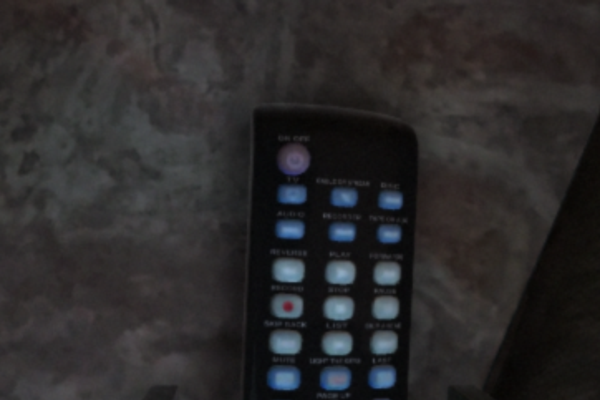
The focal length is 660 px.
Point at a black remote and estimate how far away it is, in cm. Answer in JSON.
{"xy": [315, 190], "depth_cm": 17.8}
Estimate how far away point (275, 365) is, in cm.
17.8
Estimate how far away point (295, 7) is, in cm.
20.2
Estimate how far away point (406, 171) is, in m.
0.186
